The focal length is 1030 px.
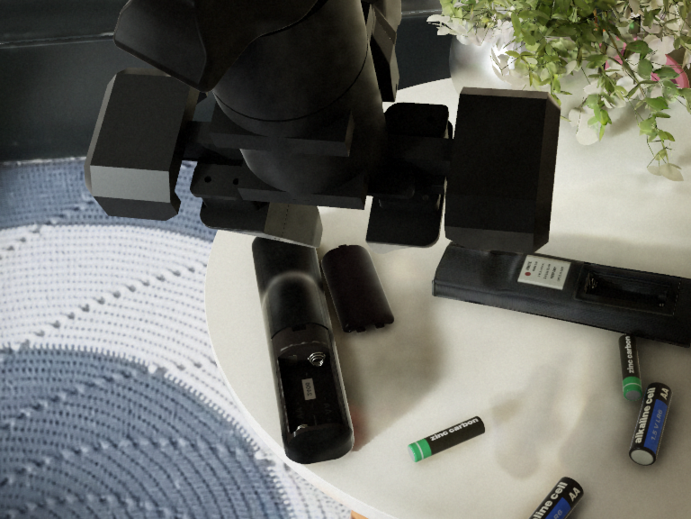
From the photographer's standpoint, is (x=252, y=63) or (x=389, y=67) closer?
(x=252, y=63)

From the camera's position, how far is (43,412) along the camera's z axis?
1359 mm

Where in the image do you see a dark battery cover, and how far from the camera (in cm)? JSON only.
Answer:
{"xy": [355, 261], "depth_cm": 67.1}

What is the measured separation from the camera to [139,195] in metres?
0.411

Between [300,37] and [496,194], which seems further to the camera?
[496,194]

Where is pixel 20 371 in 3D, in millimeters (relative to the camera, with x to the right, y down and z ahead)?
(-446, 154, 1417)

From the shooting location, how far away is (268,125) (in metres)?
0.344

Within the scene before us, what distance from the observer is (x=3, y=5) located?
1.720m

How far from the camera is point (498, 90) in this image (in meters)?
0.406

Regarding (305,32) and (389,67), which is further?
(389,67)

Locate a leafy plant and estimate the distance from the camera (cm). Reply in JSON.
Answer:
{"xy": [650, 46], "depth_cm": 74.1}

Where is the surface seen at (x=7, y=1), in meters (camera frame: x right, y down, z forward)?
(-0.566, -0.432, 1.731)

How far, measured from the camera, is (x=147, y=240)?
160.6cm

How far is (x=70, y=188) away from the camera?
172.2cm

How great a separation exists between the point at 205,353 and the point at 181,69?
3.780 feet

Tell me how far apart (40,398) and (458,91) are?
2.713 feet

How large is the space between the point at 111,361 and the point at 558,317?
0.915 metres

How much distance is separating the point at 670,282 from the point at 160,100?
13.59 inches

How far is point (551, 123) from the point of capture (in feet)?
1.285

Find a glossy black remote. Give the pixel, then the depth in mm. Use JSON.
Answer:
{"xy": [311, 389], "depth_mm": 583}

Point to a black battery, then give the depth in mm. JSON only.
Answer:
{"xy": [644, 445], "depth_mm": 538}
